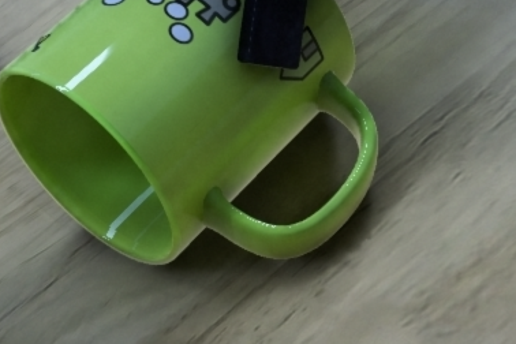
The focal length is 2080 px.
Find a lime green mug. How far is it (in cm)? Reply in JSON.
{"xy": [127, 133], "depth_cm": 66.6}
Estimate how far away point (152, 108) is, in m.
0.672
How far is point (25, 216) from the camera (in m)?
0.769
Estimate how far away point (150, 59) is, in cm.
67.9
